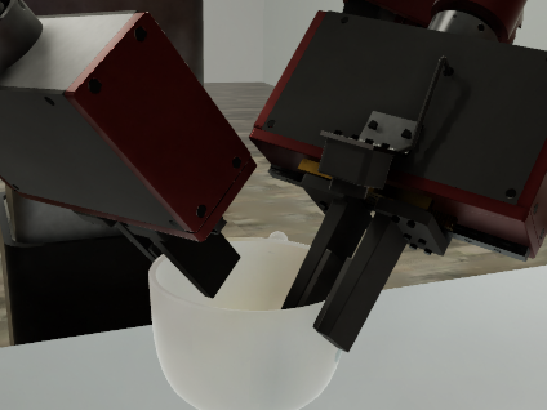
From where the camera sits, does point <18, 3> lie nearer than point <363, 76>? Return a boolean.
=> true
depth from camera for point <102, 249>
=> Estimated at 22.6 inches.
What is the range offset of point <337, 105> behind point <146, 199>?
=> by 2.7 inches
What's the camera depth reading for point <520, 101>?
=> I'd say 12.8 inches.
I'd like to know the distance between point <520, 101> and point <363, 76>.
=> About 3.2 inches apart.
